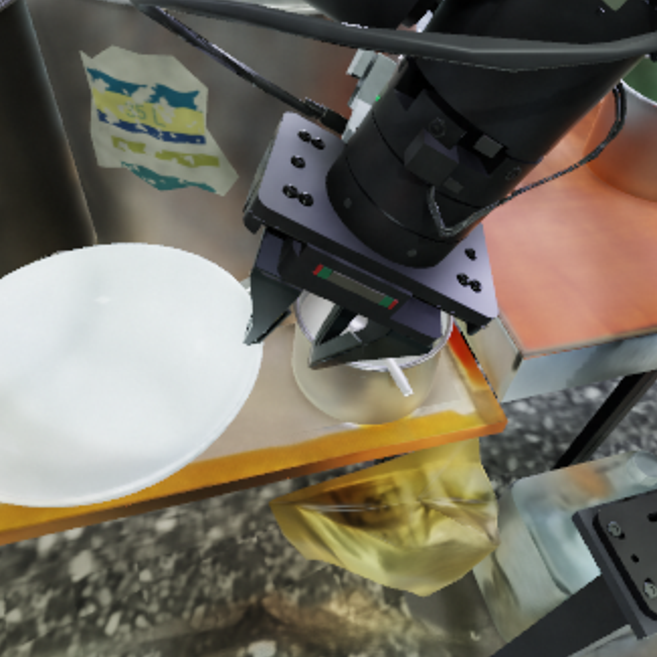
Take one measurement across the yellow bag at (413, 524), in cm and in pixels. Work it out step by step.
True span ≈ 24.9 cm
Endpoints: (311, 559), (494, 498)
Apparent span = sqrt((494 - 311)^2 + (559 - 498)^2) = 193 px
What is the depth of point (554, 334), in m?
0.498
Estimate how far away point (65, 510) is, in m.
0.471
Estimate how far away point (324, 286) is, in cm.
19.4
